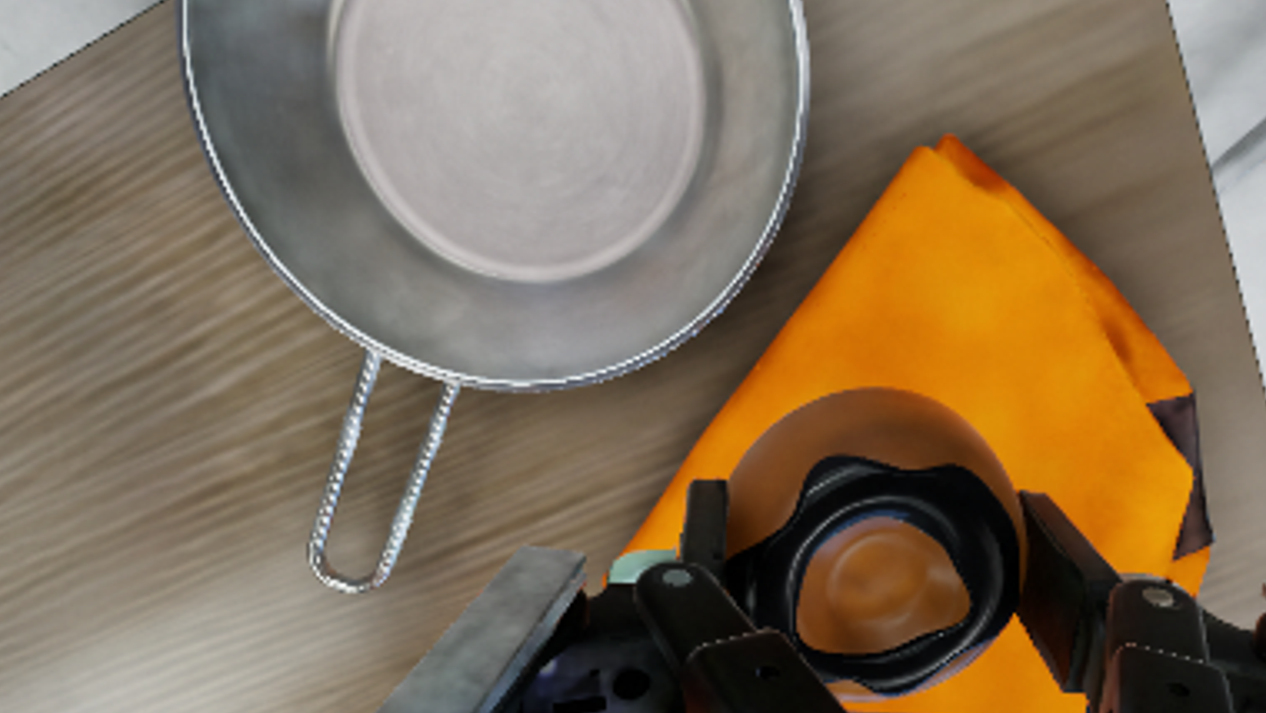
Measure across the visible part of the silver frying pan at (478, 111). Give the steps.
Real size ≈ 13.5 cm
Edge pixels: (240, 226), (809, 74)
Apparent size = √((809 - 240)² + (226 - 74)²) = 589 px
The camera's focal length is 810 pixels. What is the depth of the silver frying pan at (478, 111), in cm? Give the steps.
Distance = focal length × real size / apparent size = 810 × 13.5 / 589 = 18.6 cm
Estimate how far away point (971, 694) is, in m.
0.24
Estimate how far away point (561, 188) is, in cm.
20.6
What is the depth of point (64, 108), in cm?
20.2
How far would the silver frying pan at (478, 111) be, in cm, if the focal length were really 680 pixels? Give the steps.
Distance = focal length × real size / apparent size = 680 × 13.5 / 589 = 15.6 cm
